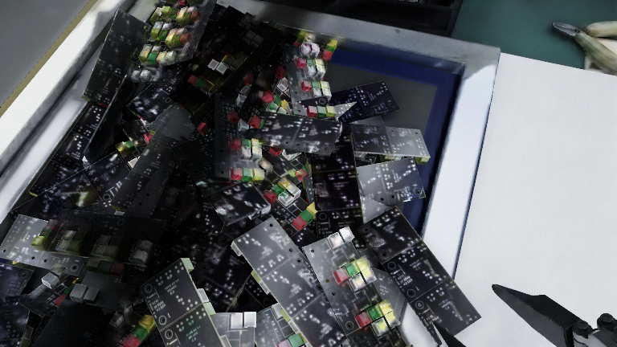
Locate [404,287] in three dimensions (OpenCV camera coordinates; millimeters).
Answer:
(73, 86, 347)

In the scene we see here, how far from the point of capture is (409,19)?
20.87 inches

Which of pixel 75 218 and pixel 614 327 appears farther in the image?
pixel 75 218

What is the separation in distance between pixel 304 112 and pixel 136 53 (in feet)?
0.691

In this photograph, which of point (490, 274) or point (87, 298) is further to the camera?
point (490, 274)

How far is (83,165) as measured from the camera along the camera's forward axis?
446 mm

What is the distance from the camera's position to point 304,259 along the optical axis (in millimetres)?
350

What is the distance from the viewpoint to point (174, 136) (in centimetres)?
43.4

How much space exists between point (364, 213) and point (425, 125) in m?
0.125

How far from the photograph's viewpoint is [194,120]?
1.406ft

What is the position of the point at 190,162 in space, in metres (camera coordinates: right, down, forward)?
(-0.102, -0.009, 0.393)

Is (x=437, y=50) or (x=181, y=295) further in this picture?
(x=437, y=50)

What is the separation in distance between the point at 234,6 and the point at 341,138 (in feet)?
0.759

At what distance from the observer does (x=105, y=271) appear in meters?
0.357

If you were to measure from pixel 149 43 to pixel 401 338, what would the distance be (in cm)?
39.9

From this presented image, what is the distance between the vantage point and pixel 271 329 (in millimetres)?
335

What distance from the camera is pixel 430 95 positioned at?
1.543ft
